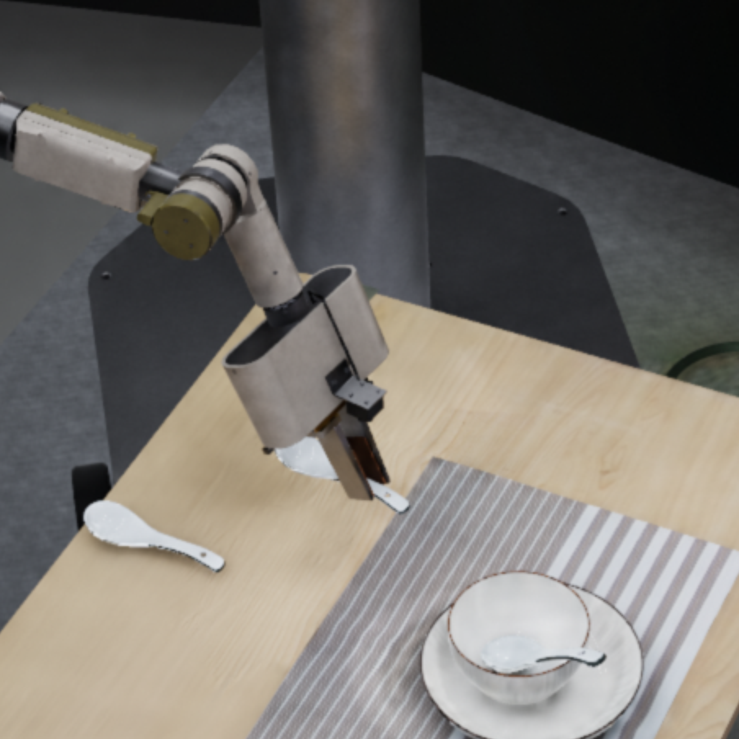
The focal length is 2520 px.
By my estimate, point (407, 716) is 2.1 m from the camera.
The z-distance from the camera to the white soup spoon at (116, 532) is 2.2 m.
The distance from the white soup spoon at (116, 532) to point (476, 182) is 0.9 m.
Taking depth into account, point (460, 306) and point (556, 519) are 0.6 m apart.
From where the picture was taken, point (460, 306) is about 2.8 m away.
